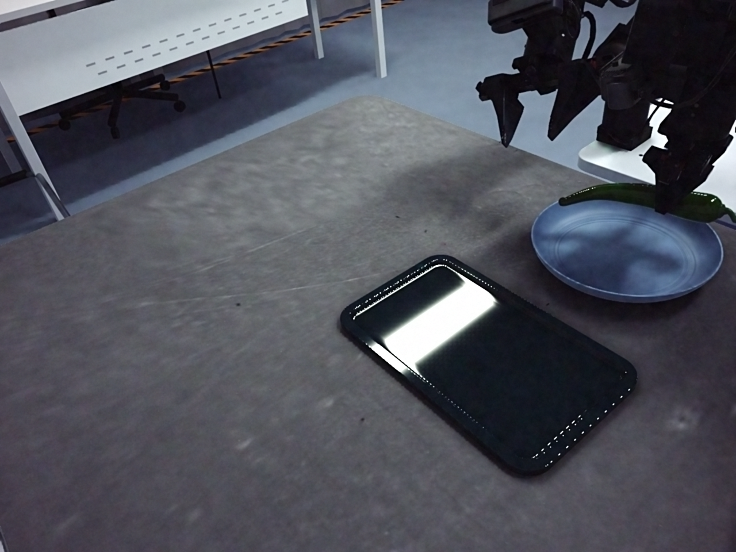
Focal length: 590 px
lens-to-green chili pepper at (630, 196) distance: 65.9 cm
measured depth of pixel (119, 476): 51.7 cm
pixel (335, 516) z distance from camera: 47.0 cm
